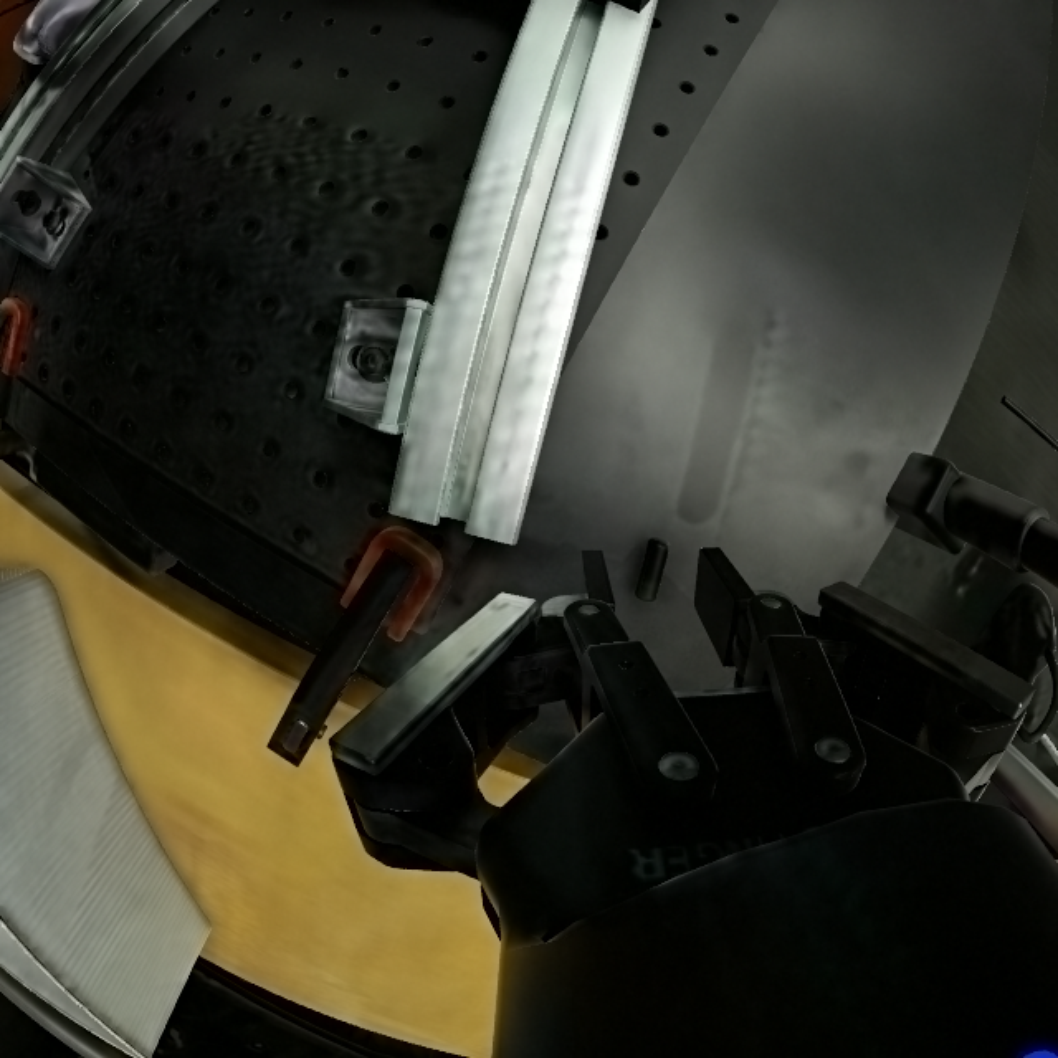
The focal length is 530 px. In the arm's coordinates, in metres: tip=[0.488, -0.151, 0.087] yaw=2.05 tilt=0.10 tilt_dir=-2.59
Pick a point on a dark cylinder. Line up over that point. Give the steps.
Dark cylinder: pixel (660, 546)
Spot straight below the gripper: (634, 544)
Offset right in the picture ≈ 0.008 m
Offset up in the picture ≈ 0.003 m
Picture right, in the arm's axes = (cos(yaw), sin(yaw)) = (cos(2.05), sin(2.05)) = (-0.461, 0.887)
Picture up, in the arm's axes = (-sin(yaw), cos(yaw)) = (-0.887, -0.461)
Move = offset right · picture right + offset up · picture up = 0.008 · (-0.461, 0.887) + 0.003 · (-0.887, -0.461) = (-0.006, 0.006) m
Target = tip + move = (0.488, -0.151) + (-0.006, 0.006) = (0.482, -0.145) m
Length of the move = √((-0.006)² + 0.006²) = 0.008 m
Lined up already (within 0.02 m)? 0.008 < 0.02, so yes
